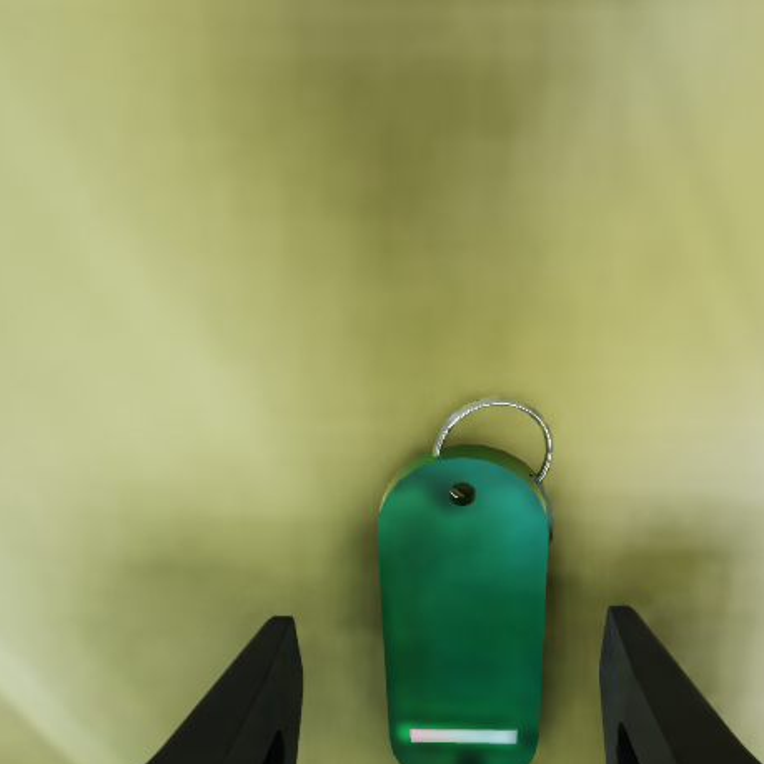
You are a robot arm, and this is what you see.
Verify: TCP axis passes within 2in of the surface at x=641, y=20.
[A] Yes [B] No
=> B
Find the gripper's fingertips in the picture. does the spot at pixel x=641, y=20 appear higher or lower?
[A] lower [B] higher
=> B
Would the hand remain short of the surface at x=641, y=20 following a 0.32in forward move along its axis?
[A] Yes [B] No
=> A
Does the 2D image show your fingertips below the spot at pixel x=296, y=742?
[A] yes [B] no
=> B
